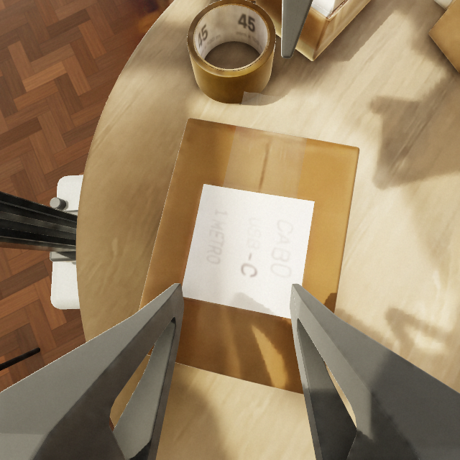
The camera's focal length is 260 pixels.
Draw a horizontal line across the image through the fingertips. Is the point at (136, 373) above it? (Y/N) N.
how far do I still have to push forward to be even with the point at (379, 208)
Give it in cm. About 17.4cm.
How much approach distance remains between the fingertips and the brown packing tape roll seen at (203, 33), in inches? About 10.5in.
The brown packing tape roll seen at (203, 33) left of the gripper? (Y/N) Y.
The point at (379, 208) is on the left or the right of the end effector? Right.
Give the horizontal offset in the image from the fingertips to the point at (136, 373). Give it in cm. 10.3cm to the left.
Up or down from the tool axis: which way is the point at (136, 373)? Down.
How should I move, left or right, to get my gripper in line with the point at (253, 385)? Right.
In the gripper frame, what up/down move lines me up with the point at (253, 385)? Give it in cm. 18.0cm down.
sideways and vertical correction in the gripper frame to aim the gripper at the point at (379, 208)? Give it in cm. 15.3cm to the right, 3.0cm down.
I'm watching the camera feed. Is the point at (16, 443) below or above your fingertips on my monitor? Below.
